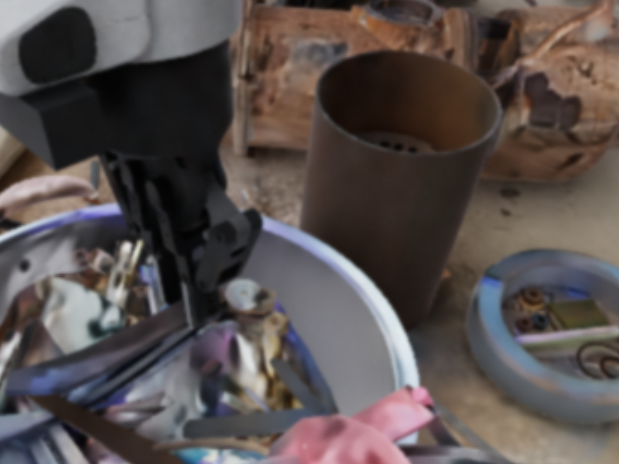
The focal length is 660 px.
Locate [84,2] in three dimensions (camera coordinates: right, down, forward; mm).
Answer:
(-86, -84, 260)

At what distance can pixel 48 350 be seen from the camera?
0.416 m

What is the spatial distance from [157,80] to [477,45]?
0.419 m

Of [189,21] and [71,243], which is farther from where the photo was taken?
[71,243]

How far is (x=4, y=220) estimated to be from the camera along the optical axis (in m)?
0.476

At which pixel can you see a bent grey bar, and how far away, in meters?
(97, 366), 0.373 meters

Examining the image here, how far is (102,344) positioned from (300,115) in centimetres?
33.9

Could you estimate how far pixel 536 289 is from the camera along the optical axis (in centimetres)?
60.7

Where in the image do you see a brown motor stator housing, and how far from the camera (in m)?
(394,163), 0.442 m

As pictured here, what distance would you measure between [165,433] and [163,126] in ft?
0.671

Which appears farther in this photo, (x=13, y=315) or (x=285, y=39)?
(x=285, y=39)

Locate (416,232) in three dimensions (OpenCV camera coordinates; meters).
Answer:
(0.074, 0.003, 0.483)

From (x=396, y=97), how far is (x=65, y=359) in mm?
329

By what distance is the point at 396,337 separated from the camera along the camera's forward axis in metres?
0.389

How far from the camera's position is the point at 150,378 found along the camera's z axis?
0.409 metres

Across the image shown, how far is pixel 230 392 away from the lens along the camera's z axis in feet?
1.414

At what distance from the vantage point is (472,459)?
1.000 feet

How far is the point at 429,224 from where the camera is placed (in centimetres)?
48.2

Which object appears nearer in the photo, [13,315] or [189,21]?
[189,21]
